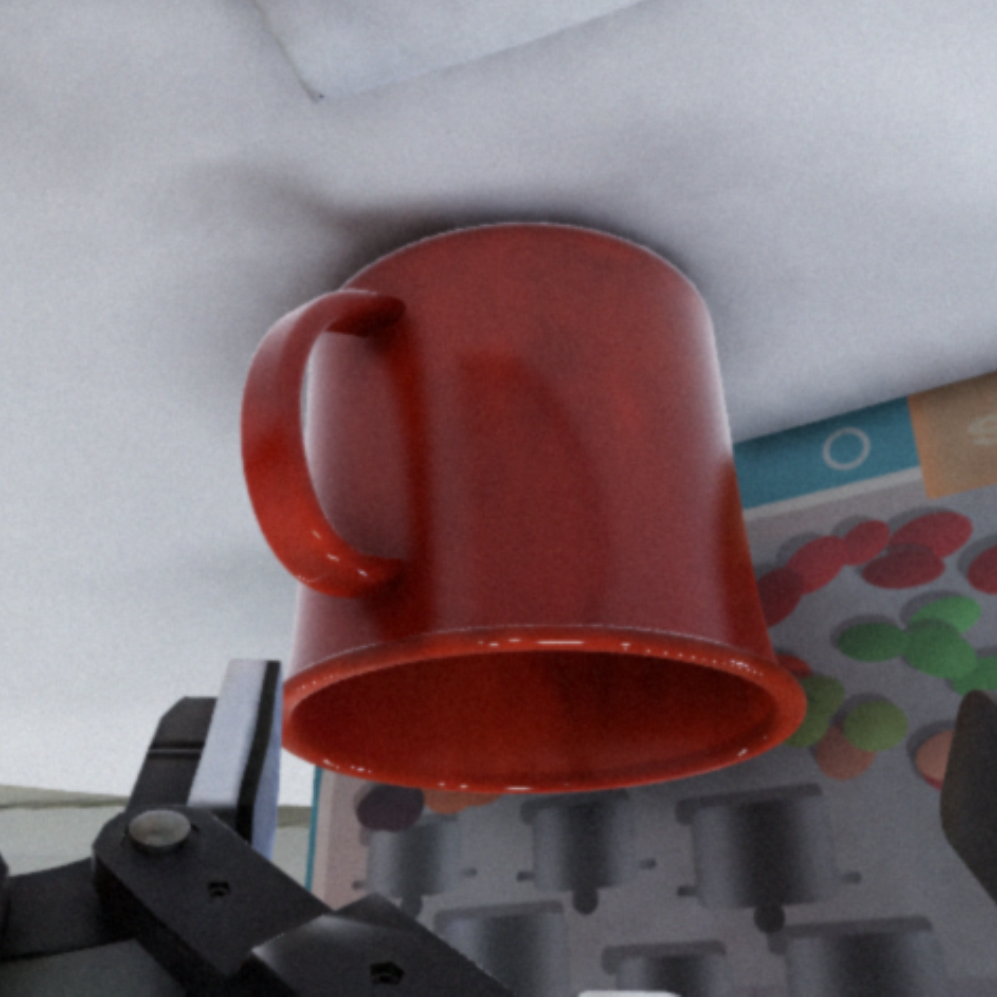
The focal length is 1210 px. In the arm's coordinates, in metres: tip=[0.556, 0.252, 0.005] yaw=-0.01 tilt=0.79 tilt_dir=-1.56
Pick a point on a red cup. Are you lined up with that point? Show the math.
Red cup: at (581, 574)
Where the gripper would land if lowered vertically: (591, 649)
Offset right in the picture: about -0.001 m
Offset up in the picture: about -0.001 m
Picture right, in the arm's axes = (cos(yaw), sin(yaw)) = (cos(-0.01), sin(-0.01)) = (1.000, -0.010)
Picture up, in the arm's axes = (-sin(yaw), cos(yaw)) = (0.010, 1.000)
Move = offset right * picture right + offset up * picture up = -0.001 * (1.000, -0.010) + (-0.001) * (0.010, 1.000) = (-0.001, -0.001) m
Goal = tip + move = (0.556, 0.252) + (-0.001, -0.001) = (0.555, 0.251) m
Distance to move = sqrt((-0.001)^2 + (-0.001)^2) = 0.001 m
Lined up (within 0.02 m)? 0.001 < 0.02, so yes
